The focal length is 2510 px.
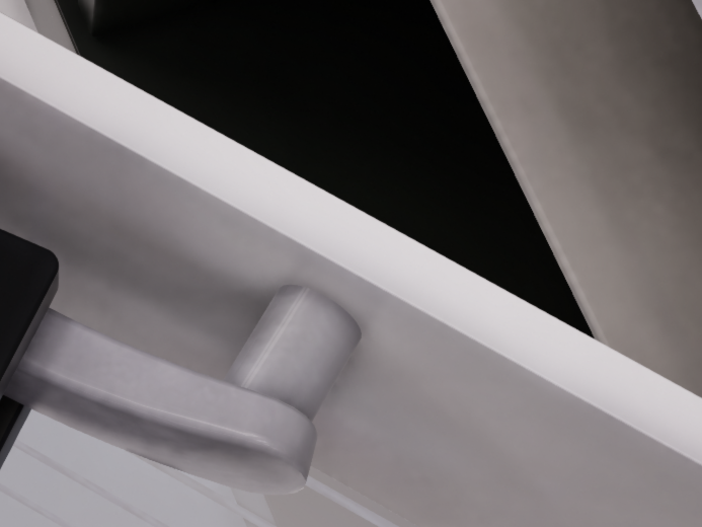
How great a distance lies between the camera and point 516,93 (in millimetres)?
528

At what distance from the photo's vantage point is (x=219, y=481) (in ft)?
1.140

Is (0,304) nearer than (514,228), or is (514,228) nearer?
(0,304)

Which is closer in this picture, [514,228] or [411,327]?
[411,327]

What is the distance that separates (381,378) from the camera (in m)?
0.359

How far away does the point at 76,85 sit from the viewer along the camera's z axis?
34.2 centimetres

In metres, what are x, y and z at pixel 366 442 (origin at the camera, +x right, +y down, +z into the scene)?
(0.002, 0.027, 0.381)

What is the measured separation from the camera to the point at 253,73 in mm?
723

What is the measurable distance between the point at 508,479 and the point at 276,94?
14.42 inches

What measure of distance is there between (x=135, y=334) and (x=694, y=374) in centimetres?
15.4

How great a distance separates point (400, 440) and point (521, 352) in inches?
1.78

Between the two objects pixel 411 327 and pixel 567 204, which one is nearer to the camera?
pixel 411 327

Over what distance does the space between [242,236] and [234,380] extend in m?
0.020

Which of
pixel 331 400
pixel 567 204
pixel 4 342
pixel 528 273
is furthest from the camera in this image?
pixel 528 273

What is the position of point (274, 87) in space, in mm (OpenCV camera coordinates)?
(-22, -50, 722)

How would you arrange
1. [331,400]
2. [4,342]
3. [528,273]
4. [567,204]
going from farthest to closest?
[528,273] > [567,204] > [331,400] > [4,342]

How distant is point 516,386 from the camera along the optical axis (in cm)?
33.9

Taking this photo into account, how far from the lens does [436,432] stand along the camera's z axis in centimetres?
36.5

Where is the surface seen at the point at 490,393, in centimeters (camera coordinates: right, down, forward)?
(1.9, 1.8, 34.5)

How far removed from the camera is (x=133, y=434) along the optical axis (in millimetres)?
340

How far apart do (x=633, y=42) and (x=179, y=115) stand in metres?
0.214

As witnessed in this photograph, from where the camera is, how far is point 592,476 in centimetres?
35.1

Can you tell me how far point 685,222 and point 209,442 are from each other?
0.208 metres
